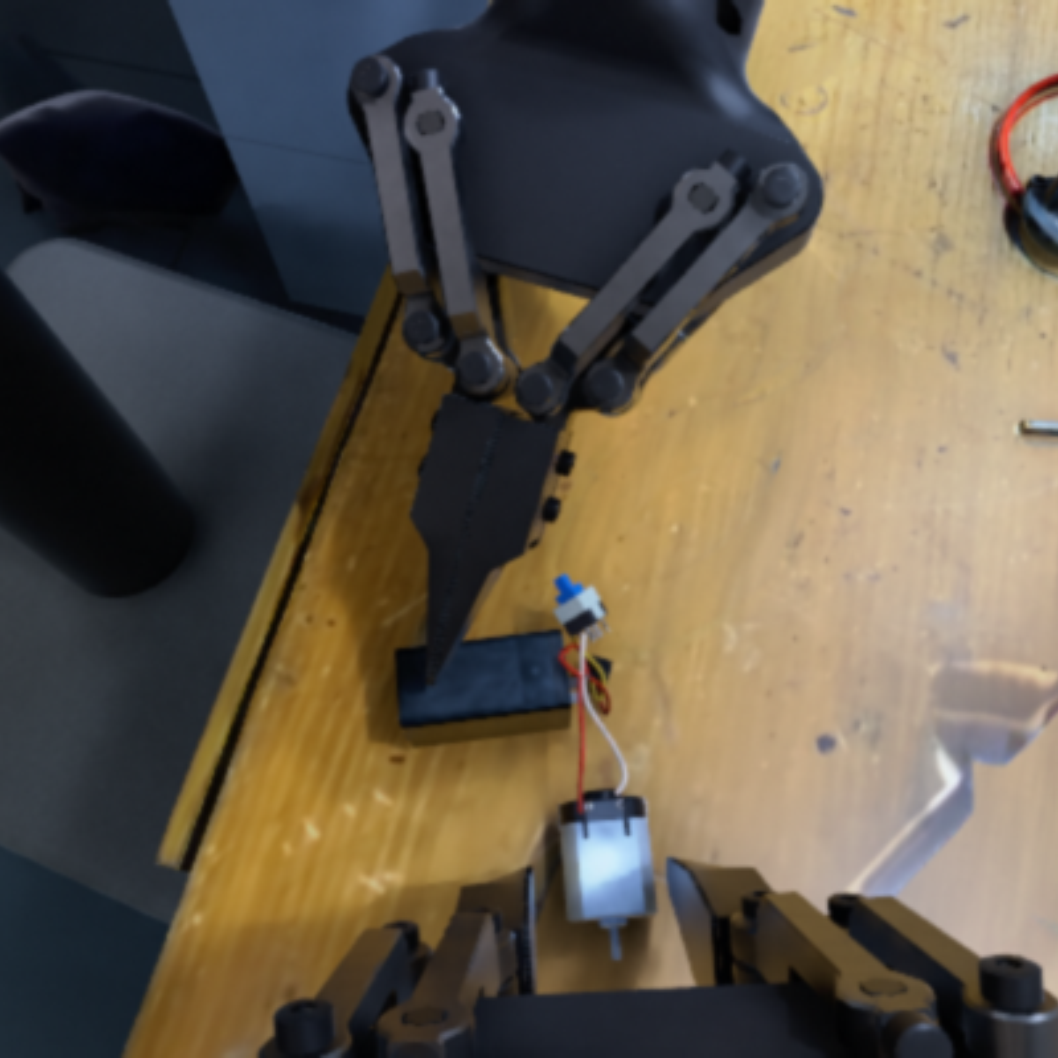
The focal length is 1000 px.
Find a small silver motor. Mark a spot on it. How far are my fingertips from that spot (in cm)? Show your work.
Where the fingertips would meet: at (600, 876), depth ≈ 22.2 cm
Small silver motor: at (607, 845), depth ≈ 21.9 cm
Forward = object depth - fingertip depth = 21.9 - 22.2 = -0.3 cm
Right of the fingertips ≈ 0.1 cm
Down from the fingertips ≈ -0.8 cm
Straight-line distance = √(forward² + right² + down²) = √((-0.3)² + 0.1² + (-0.8)²) = 0.9 cm
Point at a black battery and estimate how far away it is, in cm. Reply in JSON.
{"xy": [503, 704], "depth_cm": 22.2}
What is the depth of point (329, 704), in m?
0.248
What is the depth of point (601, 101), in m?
0.183
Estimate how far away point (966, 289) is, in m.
0.292
